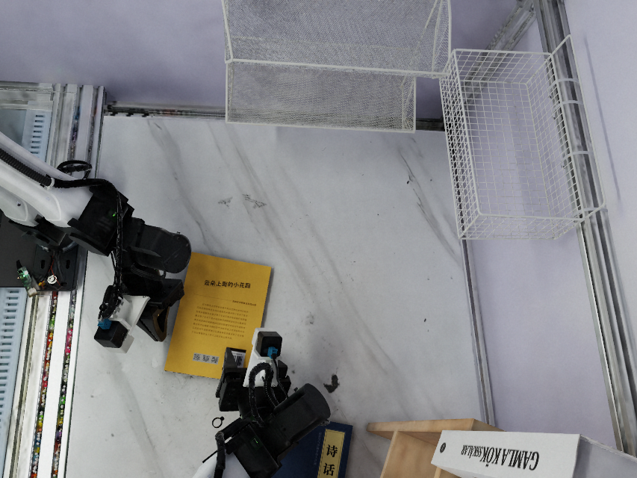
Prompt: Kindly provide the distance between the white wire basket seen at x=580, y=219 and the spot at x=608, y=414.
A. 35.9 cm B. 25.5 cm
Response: B. 25.5 cm

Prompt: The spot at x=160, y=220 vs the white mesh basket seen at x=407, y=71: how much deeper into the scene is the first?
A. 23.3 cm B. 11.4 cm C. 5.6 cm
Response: A. 23.3 cm

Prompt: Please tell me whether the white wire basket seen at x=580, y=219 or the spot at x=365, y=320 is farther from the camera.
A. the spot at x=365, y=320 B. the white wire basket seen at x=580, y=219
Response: A. the spot at x=365, y=320

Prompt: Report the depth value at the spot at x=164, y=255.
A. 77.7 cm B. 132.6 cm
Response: A. 77.7 cm

